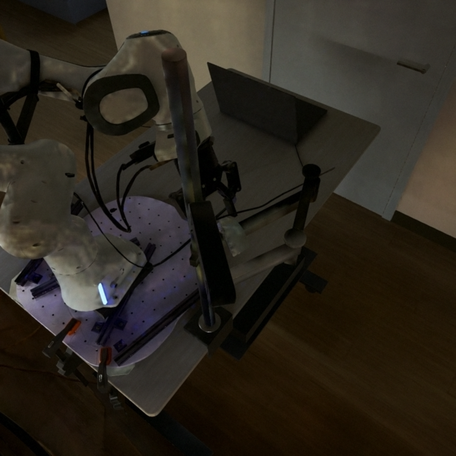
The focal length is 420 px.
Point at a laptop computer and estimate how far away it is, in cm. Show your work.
Position in the image: (278, 111)
Edge pixels: (213, 85), (312, 128)
Span in the image = √((312 - 213)² + (128 - 85)²) = 108 px
Actual span ≈ 37.5 cm
Depth = focal length · actual span / span in the image = 420 · 37.5 / 108 = 145.8 cm
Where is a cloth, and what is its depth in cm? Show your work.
Position in the image: (226, 226)
Edge pixels: (224, 239), (243, 229)
Span in the image = √((243 - 224)² + (239 - 229)²) = 21 px
Actual span ≈ 3.9 cm
Depth = focal length · actual span / span in the image = 420 · 3.9 / 21 = 78.0 cm
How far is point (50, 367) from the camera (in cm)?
206.3
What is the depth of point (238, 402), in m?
1.95
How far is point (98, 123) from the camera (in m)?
0.62
